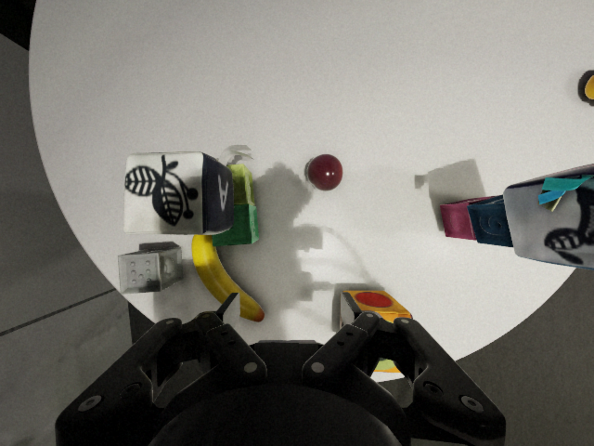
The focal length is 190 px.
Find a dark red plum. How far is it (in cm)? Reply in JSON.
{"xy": [327, 172], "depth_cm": 26.4}
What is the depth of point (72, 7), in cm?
30.1
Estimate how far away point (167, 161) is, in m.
0.177
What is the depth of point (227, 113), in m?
0.308
